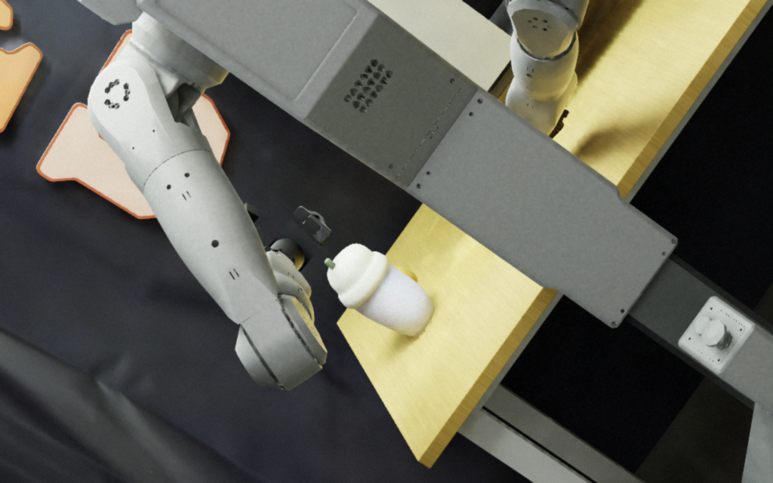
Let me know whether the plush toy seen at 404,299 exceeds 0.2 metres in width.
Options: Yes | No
No
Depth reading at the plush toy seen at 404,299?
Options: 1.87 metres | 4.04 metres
4.04 metres
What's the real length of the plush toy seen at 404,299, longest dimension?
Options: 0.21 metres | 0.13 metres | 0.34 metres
0.21 metres
